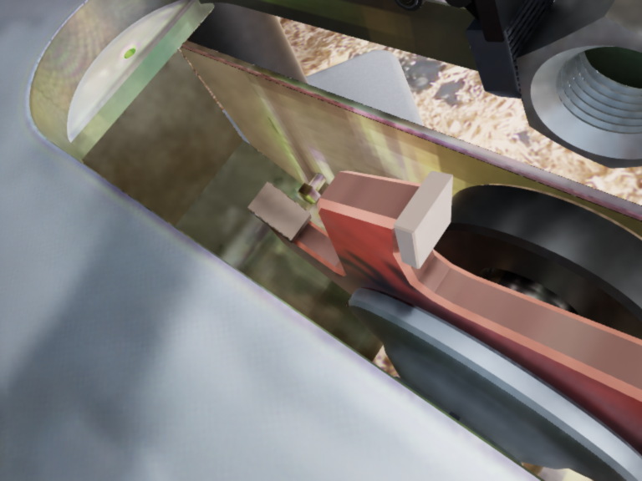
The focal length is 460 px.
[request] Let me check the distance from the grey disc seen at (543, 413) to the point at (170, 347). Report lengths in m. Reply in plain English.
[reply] Between the grey disc seen at (543, 413) and the point at (170, 347), the distance is 0.079 m.
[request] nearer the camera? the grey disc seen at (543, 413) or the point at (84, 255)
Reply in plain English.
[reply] For the grey disc seen at (543, 413) versus the point at (84, 255), closer to the camera is the grey disc seen at (543, 413).
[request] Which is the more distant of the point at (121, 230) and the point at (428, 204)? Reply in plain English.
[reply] Given the point at (121, 230) and the point at (428, 204), the farther one from the lens is the point at (121, 230).
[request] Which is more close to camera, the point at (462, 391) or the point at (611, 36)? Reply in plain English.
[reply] Of the point at (462, 391) and the point at (611, 36), the camera is closer to the point at (611, 36).
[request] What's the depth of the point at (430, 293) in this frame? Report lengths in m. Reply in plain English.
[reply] The z-distance from the camera to the point at (430, 293) is 0.094 m.
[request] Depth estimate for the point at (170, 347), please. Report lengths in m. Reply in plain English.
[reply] Looking through the camera, the point at (170, 347) is about 0.104 m away.
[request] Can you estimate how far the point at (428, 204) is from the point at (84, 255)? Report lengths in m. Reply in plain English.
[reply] The distance of the point at (84, 255) from the point at (428, 204) is about 0.100 m.
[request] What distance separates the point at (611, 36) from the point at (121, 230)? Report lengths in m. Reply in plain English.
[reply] Between the point at (611, 36) and the point at (121, 230), the distance is 0.117 m.
